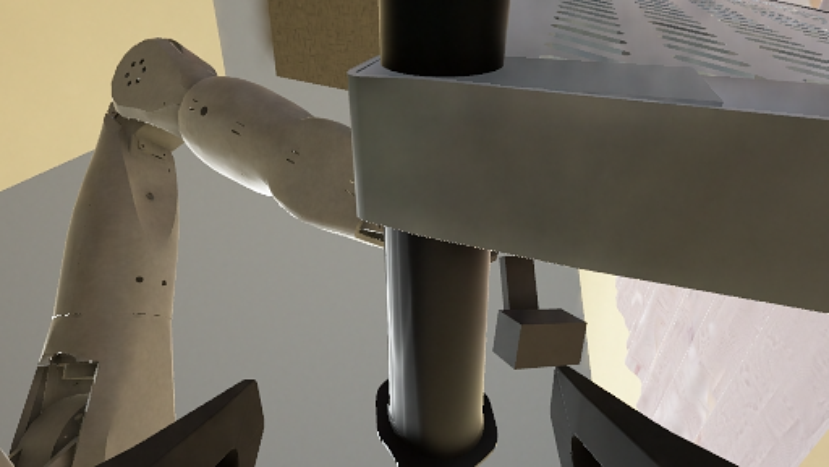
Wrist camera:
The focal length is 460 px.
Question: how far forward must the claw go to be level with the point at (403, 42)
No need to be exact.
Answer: 2 centimetres

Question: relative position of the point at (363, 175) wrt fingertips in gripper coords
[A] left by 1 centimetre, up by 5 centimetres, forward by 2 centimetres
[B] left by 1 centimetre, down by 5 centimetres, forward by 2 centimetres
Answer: A

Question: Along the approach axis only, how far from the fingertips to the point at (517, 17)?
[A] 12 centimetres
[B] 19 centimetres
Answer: A

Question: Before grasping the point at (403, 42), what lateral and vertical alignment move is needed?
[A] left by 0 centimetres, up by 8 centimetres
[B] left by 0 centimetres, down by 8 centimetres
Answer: A

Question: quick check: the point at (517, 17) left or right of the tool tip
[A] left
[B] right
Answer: B

